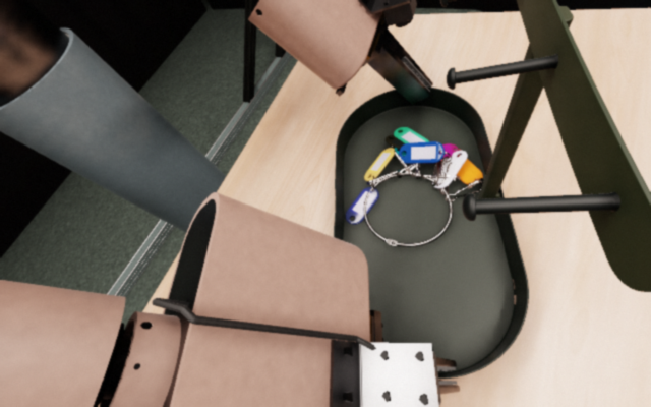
The spot at pixel (38,267) lies at roughly 1.448 m from the camera.
The photo places the dark key stand located at (438,298) at a depth of 0.262 m.
The spot at pixel (489,55) lies at roughly 0.395 m from the camera.
In this image, the depth of the spot at pixel (464,253) is roughly 0.274 m.
Along the camera's viewing axis, the spot at pixel (404,162) is 0.324 m out.
Comparing the spot at pixel (104,320) and the spot at pixel (190,154), the more distant object is the spot at pixel (190,154).
The dark key stand located at (438,298) lies at a distance from the spot at pixel (489,55) of about 0.331 m.
